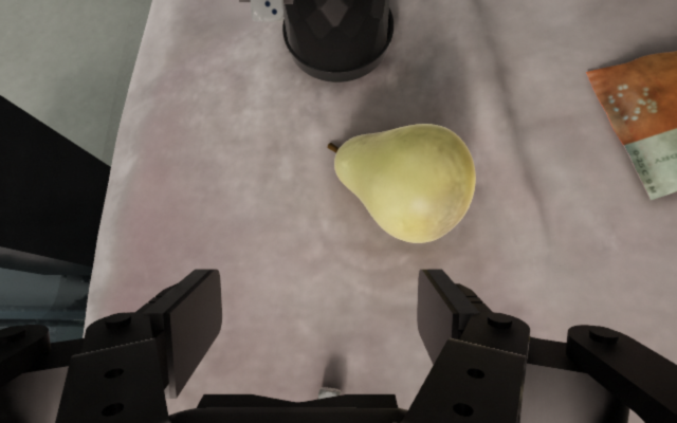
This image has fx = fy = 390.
camera-to-point at (379,164) distance (millimetres): 216
the point at (606,344) camera range (millimetres): 75
distance camera to the yellow pear near (419,179) (millimetres): 201
